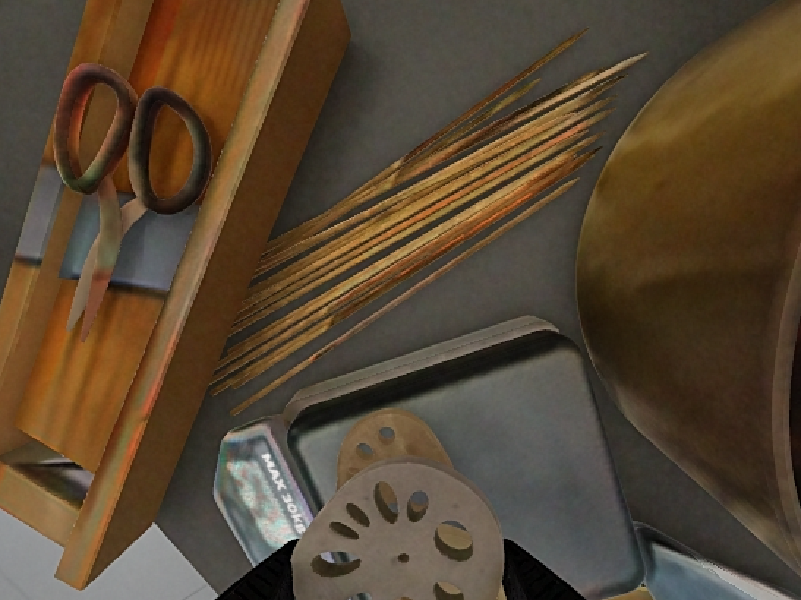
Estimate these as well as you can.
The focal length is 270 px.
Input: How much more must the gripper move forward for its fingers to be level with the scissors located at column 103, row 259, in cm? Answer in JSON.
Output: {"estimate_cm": 2.5}
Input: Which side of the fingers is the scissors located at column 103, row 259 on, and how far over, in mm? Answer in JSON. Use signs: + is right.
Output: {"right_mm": -133}
